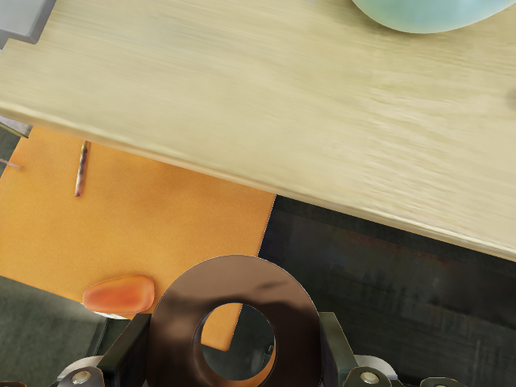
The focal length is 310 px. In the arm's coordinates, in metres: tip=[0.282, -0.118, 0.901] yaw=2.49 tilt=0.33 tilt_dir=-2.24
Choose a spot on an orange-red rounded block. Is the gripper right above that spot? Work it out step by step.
Orange-red rounded block: pixel (122, 289)
Going straight down, the gripper lands at: (253, 270)
Gap right in the picture ≈ -0.163 m
Gap up in the picture ≈ -0.006 m
Picture right, in the arm's axes = (cos(yaw), sin(yaw)) = (cos(2.49), sin(2.49)) = (-0.795, 0.606)
Picture up, in the arm's axes = (-sin(yaw), cos(yaw)) = (-0.606, -0.795)
Move = gap right × picture right + gap up × picture up = -0.163 × (-0.795, 0.606) + (-0.006) × (-0.606, -0.795) = (0.133, -0.094) m
New position = tip + move = (0.282, -0.118) + (0.133, -0.094) = (0.415, -0.212) m
Distance to move = √(0.133² + (-0.094)²) = 0.163 m
Lined up (within 0.02 m)? 0.163 ≥ 0.02, so no
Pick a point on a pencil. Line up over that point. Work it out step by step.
Pencil: pixel (78, 185)
Going straight down, the gripper lands at: (253, 270)
Gap right in the picture ≈ -0.245 m
Gap up in the picture ≈ 0.138 m
Picture right, in the arm's axes = (cos(yaw), sin(yaw)) = (cos(2.49), sin(2.49)) = (-0.795, 0.606)
Picture up, in the arm's axes = (-sin(yaw), cos(yaw)) = (-0.606, -0.795)
Move = gap right × picture right + gap up × picture up = -0.245 × (-0.795, 0.606) + 0.138 × (-0.606, -0.795) = (0.111, -0.258) m
New position = tip + move = (0.282, -0.118) + (0.111, -0.258) = (0.393, -0.376) m
Distance to move = √(0.111² + (-0.258)²) = 0.281 m
Already lined up (within 0.02 m)? 0.281 ≥ 0.02, so no
